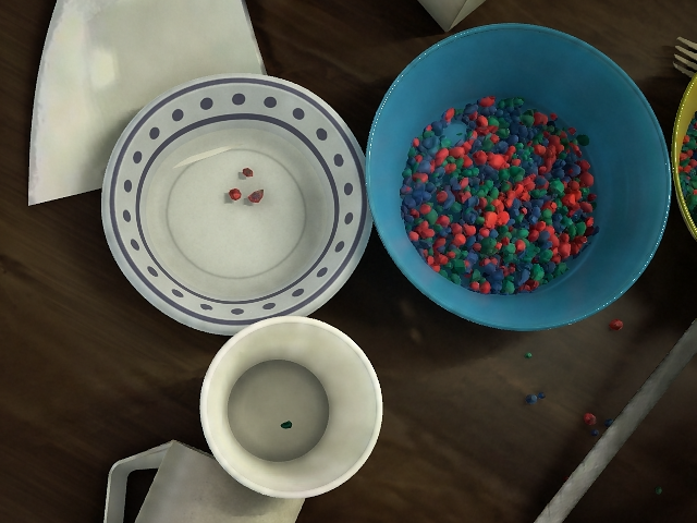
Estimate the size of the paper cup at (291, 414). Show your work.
Actual span ≈ 8.8 cm
Edge pixels: (291, 315), (291, 498)
Span in pixels = 498 - 315 = 183 px
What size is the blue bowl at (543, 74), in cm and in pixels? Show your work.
Actual span ≈ 17.6 cm
Edge pixels: (407, 66), (629, 288)
Span in pixels = √((629 - 407)² + (288 - 66)²) = 314 px
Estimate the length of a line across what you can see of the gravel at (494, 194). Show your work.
Actual span ≈ 2.2 cm
Edge pixels: (479, 199), (512, 190)
Span in pixels = √((512 - 479)² + (199 - 190)²) = 34 px
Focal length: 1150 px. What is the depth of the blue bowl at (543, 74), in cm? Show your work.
Depth = focal length · actual span / span in pixels = 1150 · 17.6 / 314 = 64.5 cm
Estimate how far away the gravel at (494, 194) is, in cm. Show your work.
Depth = focal length · actual span / span in pixels = 1150 · 2.2 / 34 = 74.4 cm
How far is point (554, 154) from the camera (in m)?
0.702
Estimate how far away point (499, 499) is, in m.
0.680
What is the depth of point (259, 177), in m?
0.690
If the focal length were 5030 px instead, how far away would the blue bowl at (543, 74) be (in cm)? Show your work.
Depth = focal length · actual span / span in pixels = 5030 · 17.6 / 314 = 281.9 cm
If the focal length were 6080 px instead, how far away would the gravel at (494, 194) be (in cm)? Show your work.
Depth = focal length · actual span / span in pixels = 6080 · 2.2 / 34 = 393.4 cm
